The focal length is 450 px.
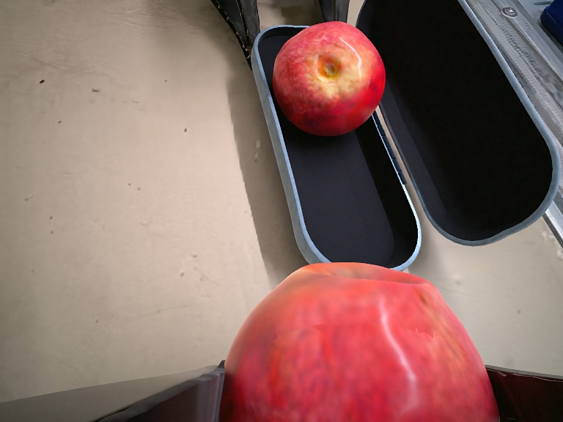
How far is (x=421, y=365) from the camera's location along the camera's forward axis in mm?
74

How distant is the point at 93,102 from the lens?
253 mm

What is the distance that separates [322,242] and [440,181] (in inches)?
2.55

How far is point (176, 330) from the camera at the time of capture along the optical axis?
19.2cm

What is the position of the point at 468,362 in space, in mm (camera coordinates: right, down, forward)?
(33, 27, 80)

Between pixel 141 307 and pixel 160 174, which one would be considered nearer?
pixel 141 307

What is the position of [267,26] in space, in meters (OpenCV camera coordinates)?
(-0.009, -0.126, 0.304)

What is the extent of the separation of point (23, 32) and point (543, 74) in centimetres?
34.5

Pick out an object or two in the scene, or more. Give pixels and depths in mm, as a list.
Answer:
- red apple (323,72): 209 mm

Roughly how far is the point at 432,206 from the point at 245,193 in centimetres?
9.3

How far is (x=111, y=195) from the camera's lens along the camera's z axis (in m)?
0.22

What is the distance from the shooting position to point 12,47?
269mm

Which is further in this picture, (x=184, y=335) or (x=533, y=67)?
(x=533, y=67)

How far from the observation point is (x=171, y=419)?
0.161 ft

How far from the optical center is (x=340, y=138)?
252mm

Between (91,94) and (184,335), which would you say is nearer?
(184,335)

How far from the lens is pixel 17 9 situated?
0.29 m

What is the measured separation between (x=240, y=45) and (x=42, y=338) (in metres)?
0.20
